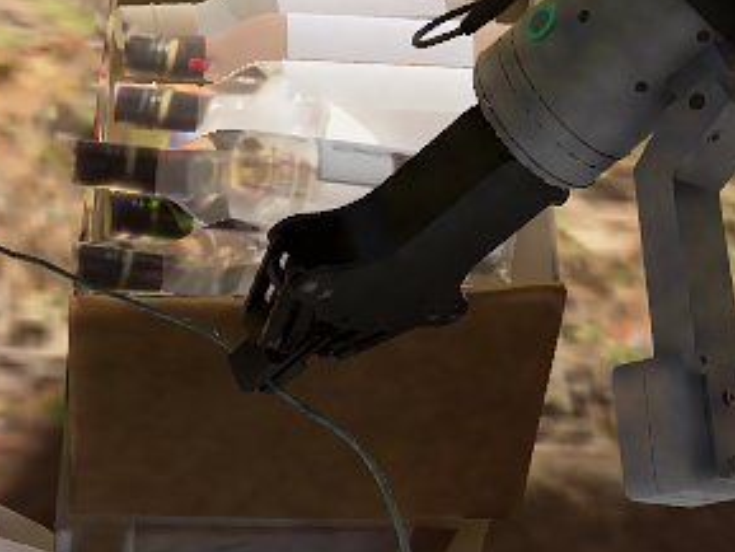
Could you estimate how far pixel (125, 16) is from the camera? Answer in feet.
It's roughly 5.2 feet from the lens.
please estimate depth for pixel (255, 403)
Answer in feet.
Roughly 4.7 feet.
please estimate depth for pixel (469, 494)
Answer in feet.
Around 4.9 feet.
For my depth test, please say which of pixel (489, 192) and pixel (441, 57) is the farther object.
Pixel (441, 57) is the farther one.
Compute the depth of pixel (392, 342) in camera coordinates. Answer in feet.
Depth: 4.6 feet.
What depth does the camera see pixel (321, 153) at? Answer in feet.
The depth is 4.7 feet.
